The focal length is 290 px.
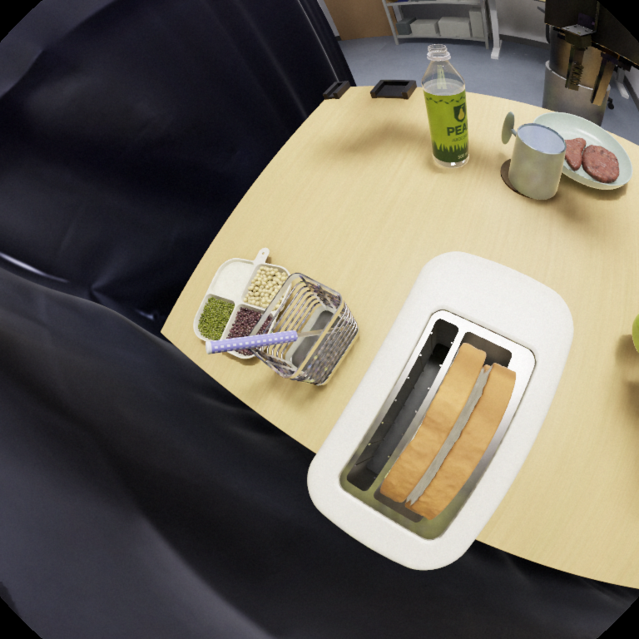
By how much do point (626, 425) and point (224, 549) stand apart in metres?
0.49

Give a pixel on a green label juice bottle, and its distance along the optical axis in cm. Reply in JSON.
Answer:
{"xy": [451, 91], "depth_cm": 28.5}

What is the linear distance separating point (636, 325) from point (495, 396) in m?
0.29

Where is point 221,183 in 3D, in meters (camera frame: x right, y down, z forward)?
(-0.398, -0.554, 1.053)

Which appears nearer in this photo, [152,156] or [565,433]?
[565,433]

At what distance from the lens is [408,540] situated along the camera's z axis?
0.469 feet

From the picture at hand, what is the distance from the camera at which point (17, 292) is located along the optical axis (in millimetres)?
419

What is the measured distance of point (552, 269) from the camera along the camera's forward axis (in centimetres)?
31.0

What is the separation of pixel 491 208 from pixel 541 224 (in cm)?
8.4

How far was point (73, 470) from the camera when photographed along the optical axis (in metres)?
0.18

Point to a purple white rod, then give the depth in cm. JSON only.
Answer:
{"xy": [230, 344], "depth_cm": 29.8}

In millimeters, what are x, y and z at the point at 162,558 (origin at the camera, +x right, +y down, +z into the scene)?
(-130, 198, 159)

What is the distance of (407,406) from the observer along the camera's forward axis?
9.38 inches

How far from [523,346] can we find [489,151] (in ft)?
1.46

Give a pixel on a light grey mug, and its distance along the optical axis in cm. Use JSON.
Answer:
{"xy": [528, 172], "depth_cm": 31.3}

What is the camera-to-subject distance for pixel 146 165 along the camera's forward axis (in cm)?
77.7

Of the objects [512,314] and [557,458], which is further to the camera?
[557,458]

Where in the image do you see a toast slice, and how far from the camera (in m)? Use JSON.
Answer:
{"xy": [461, 385], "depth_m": 0.121}

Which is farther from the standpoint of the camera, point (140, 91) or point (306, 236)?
point (140, 91)

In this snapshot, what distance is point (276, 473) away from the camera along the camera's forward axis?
48.3 cm

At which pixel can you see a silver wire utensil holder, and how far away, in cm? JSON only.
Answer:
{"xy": [309, 361], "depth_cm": 39.8}

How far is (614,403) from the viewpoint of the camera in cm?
22.1

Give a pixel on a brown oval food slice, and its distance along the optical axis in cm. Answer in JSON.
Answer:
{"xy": [599, 165], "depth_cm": 29.4}
